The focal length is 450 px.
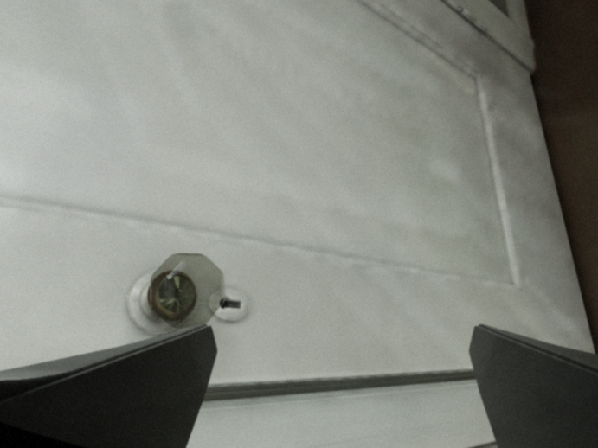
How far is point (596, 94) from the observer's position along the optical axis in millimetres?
954

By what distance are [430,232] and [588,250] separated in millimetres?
506

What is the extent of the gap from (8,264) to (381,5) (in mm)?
656

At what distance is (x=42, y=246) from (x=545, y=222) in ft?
2.915

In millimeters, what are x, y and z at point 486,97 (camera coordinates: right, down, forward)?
(390, -264, 886)

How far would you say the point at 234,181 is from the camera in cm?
47.7

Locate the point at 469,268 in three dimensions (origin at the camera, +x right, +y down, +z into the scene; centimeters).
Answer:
(27.4, 7.1, 69.8)

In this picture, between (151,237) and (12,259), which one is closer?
(12,259)

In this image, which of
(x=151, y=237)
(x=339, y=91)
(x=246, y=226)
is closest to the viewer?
(x=151, y=237)

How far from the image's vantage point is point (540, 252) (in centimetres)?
84.2

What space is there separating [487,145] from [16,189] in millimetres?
772

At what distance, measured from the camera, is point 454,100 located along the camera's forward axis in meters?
0.824

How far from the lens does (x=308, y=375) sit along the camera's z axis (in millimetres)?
450

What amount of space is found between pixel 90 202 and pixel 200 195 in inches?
3.79

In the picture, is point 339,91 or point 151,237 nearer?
point 151,237

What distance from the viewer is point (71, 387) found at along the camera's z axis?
7.2 centimetres

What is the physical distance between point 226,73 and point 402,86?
340mm

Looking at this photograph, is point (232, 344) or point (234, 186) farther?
point (234, 186)

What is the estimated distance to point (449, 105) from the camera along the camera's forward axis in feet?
2.647

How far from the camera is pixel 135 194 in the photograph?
16.19 inches

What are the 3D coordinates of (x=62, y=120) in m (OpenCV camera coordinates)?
(-0.192, -0.086, 0.392)

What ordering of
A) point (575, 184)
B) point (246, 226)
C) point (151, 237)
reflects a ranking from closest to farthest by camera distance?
point (151, 237) < point (246, 226) < point (575, 184)

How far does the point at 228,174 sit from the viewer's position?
0.474 m
